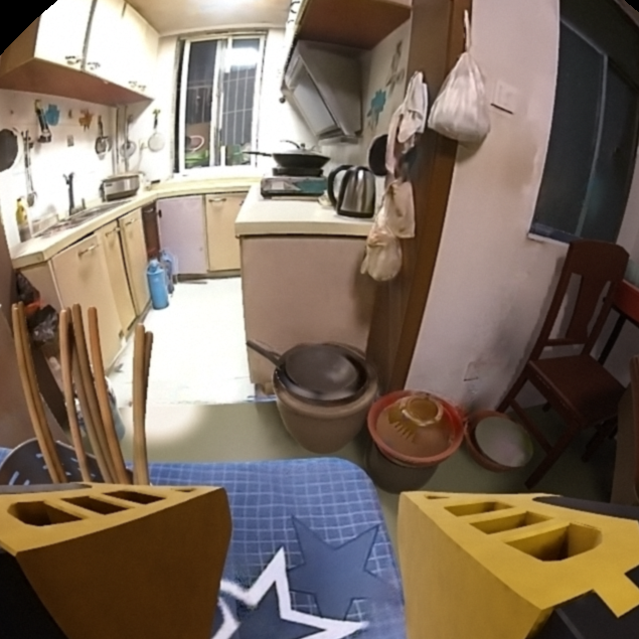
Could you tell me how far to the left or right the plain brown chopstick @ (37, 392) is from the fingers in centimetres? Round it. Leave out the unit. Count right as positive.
-19
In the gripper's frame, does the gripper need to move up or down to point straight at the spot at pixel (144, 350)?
up
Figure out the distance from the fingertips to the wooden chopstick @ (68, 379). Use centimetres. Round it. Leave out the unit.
15
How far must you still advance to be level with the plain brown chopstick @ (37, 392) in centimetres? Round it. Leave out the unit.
6
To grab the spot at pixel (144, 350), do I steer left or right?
left
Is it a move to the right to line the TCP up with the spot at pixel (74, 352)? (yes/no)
No.
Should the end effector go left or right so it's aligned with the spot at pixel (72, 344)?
left
